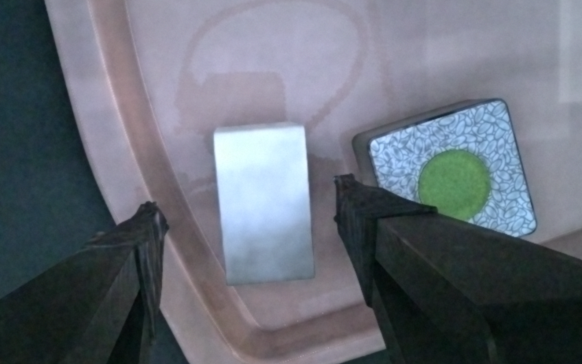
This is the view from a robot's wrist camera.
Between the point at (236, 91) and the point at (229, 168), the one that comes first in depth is the point at (229, 168).
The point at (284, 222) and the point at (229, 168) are 1.8 cm apart.
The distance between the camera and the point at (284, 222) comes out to 14.9 cm.
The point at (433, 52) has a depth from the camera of 18.6 cm.
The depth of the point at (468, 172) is 16.8 cm.
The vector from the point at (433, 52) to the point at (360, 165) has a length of 3.8 cm.
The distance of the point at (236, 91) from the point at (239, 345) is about 7.2 cm.
